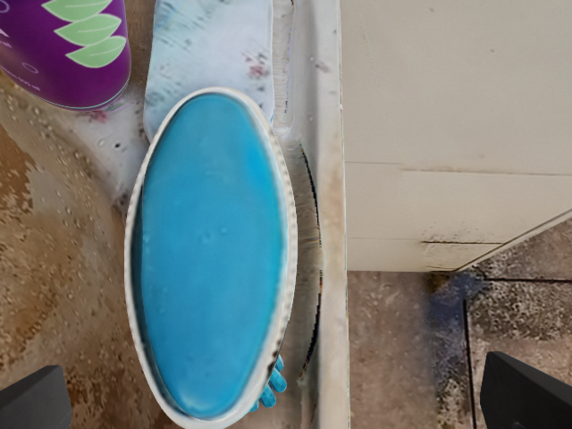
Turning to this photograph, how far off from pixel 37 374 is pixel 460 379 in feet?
3.61

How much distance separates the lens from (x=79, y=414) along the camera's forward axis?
0.39 meters

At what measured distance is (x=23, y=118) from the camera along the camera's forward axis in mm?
262

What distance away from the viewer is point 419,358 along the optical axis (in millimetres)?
1084

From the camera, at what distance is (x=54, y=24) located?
0.627 ft

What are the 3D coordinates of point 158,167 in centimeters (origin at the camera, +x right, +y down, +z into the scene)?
(-4.9, -1.8, 20.1)

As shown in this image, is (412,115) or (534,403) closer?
(534,403)

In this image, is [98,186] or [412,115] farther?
[412,115]

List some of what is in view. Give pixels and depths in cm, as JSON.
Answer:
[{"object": "blue oval scrubbing brush", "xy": [192, 246], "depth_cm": 19.0}]

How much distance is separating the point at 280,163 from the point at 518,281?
1.08 meters

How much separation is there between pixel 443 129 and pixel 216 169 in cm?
33.5

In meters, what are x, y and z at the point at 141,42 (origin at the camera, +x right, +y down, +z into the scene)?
(-0.073, -0.086, 0.265)

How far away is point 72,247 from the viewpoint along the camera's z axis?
13.79 inches

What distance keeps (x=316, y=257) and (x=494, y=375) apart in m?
0.12

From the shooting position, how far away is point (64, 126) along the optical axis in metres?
0.25

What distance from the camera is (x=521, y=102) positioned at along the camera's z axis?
43.1cm

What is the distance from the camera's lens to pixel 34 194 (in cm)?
33.6
